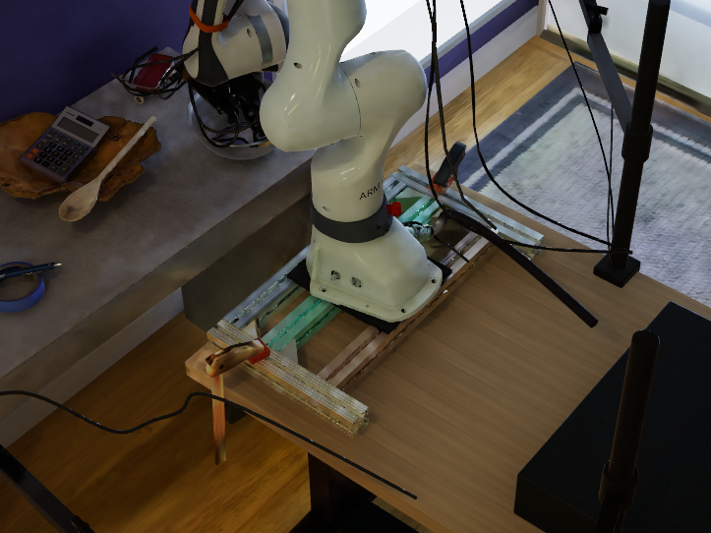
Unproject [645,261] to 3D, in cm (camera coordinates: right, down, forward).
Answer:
(69.3, -1.3, 351.8)

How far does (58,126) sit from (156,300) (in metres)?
0.40

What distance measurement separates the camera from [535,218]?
11.897ft

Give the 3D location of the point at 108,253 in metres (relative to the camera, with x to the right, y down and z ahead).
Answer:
(-0.420, -0.023, 2.492)

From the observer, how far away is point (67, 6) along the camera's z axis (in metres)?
2.68

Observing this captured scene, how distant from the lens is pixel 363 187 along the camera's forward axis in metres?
2.20

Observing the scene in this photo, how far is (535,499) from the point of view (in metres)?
2.02

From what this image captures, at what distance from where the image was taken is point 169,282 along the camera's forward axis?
2.52 metres

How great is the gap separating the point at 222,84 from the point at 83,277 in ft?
1.32

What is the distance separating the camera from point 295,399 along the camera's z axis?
7.276 ft

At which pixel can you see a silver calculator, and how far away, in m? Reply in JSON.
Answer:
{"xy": [66, 135], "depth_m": 2.648}

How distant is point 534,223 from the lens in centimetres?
250.0

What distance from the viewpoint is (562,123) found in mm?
3883

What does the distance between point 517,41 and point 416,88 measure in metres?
2.05

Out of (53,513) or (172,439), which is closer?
(53,513)

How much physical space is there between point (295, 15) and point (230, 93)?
1.455 ft

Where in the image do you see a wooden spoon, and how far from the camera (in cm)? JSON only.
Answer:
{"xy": [70, 208], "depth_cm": 248.9}

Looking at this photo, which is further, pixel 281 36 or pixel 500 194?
pixel 500 194

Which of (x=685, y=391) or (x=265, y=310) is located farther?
(x=265, y=310)
